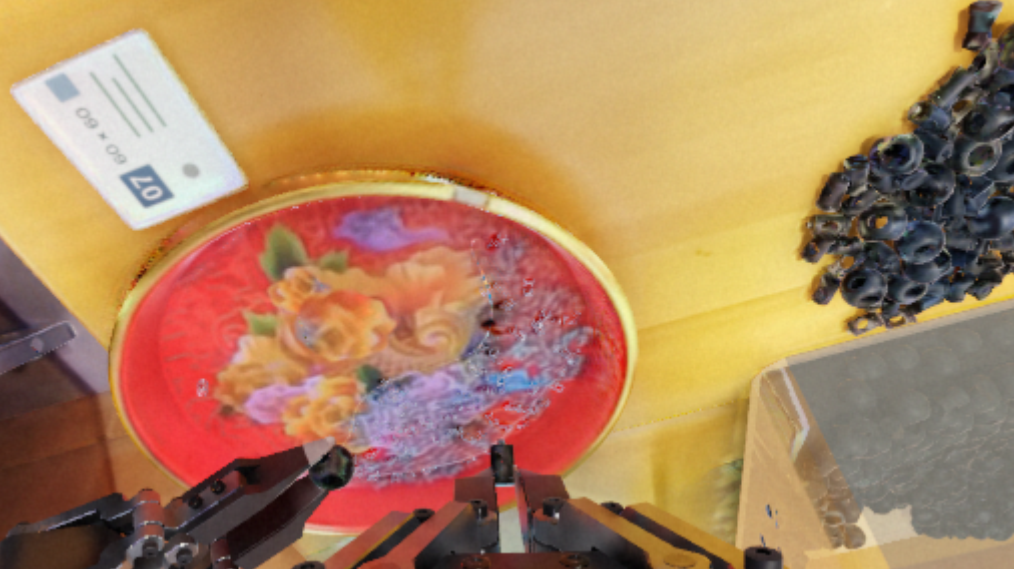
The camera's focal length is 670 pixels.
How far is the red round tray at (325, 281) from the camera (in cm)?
26.2
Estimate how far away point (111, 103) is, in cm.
21.7
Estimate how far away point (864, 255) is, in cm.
29.5
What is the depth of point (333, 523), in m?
0.36
